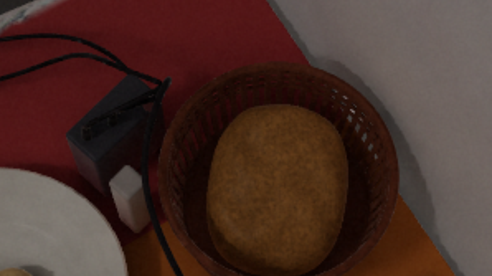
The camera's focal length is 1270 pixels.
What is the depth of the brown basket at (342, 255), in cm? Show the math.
Actual size ≈ 17.2 cm
Edge pixels: (199, 89), (358, 263)
Size in the image = √((358 - 199)² + (263 - 89)²) = 236 px
Distance from the camera = focal length × actual size / size in the image = 1270 × 17.2 / 236 = 92.6 cm
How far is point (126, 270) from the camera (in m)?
0.928
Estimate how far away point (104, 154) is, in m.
0.903
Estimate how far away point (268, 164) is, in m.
0.925
